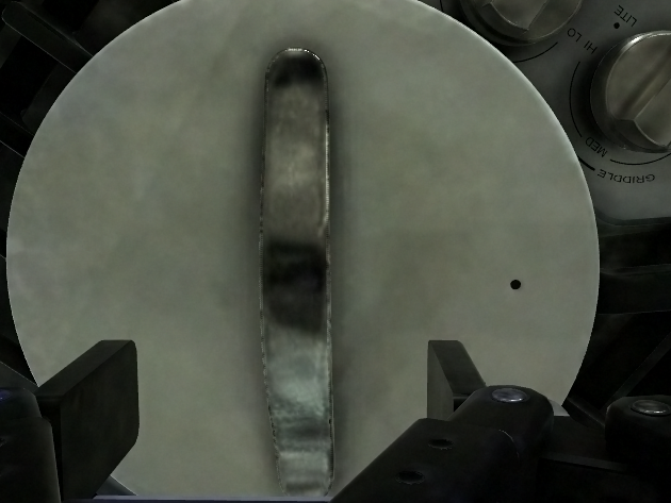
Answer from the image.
So how far away from us is the hob grate @ [29, 67] in this picture? Use a full sentence.

The hob grate @ [29, 67] sits 11.1 inches from the camera.

So how far away from us is pixel [294, 349] in this picture? Use a full sentence.

Pixel [294, 349] sits 9.3 inches from the camera.

So how far away from us is pixel [641, 454] in this picture? Use a full sentence.

Pixel [641, 454] sits 3.8 inches from the camera.

So how far away from us is pixel [247, 274] in this picture? Use a full sentence.

Pixel [247, 274] sits 10.2 inches from the camera.

